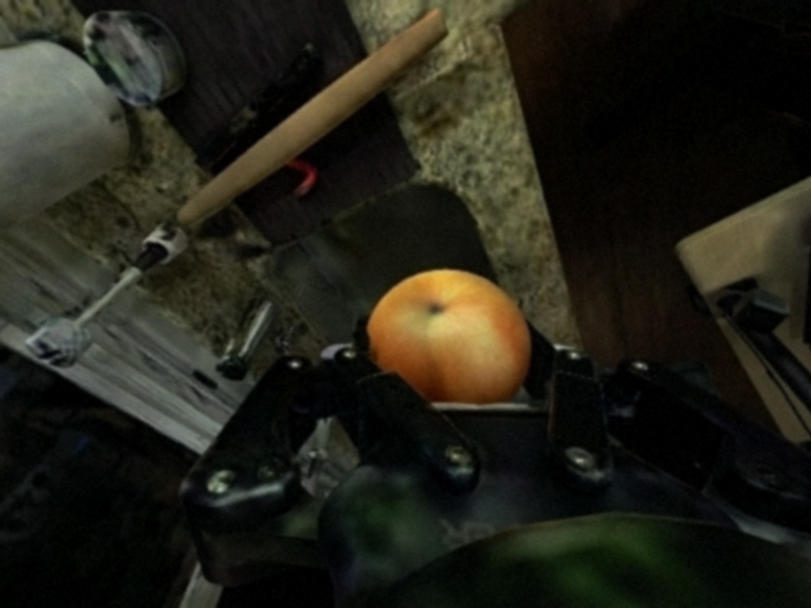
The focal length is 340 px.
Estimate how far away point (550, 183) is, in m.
1.339
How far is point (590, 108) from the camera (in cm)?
115.1
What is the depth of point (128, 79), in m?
0.389
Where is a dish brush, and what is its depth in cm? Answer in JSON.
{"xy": [169, 240], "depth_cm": 59.1}
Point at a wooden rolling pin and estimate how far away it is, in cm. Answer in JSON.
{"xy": [326, 114], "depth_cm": 40.4}
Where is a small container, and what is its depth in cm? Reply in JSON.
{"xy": [124, 38], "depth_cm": 36.2}
